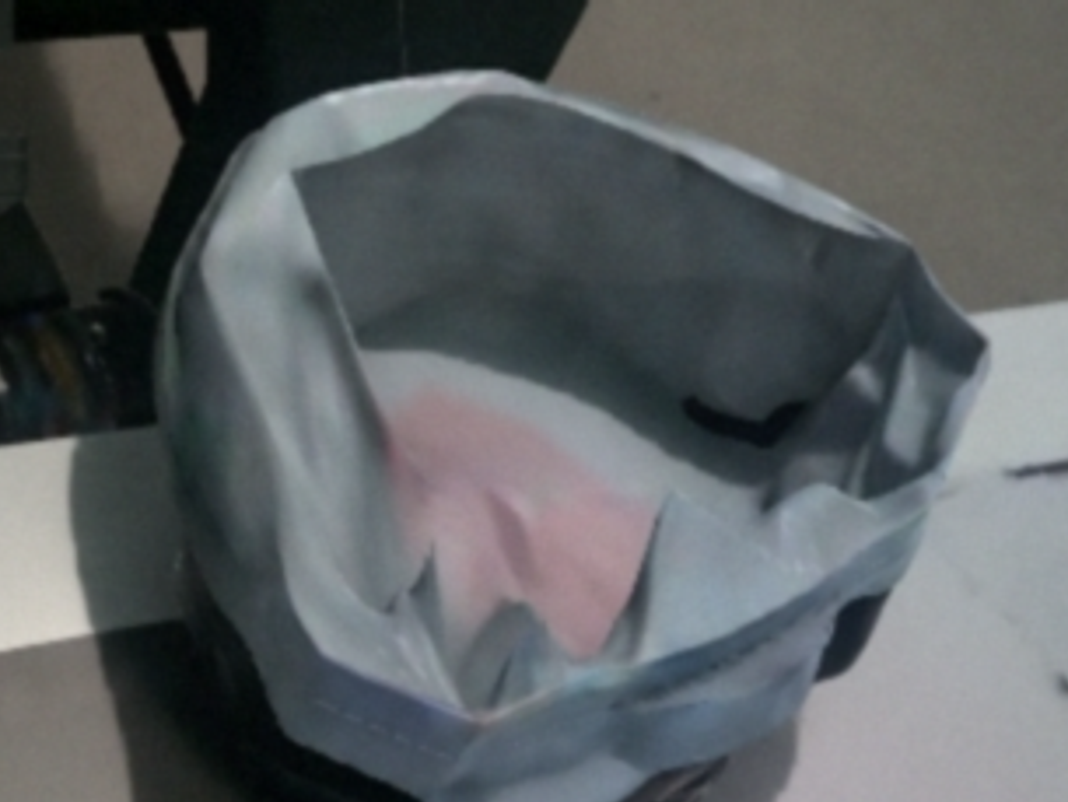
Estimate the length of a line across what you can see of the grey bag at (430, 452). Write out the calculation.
True size: about 26.5 cm
Opposite edges: (157, 316), (853, 664)
Apparent size = sqrt((853 - 157)^2 + (664 - 316)^2) = 778 px
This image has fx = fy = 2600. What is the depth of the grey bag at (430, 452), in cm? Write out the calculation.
Depth = focal length * true size / apparent size = 2600 * 26.5 / 778 = 88.6 cm
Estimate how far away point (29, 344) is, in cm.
118.5
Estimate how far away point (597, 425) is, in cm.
100.8
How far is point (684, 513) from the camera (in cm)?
80.2
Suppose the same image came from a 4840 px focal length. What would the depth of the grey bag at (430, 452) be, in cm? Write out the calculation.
Depth = focal length * true size / apparent size = 4840 * 26.5 / 778 = 164.9 cm
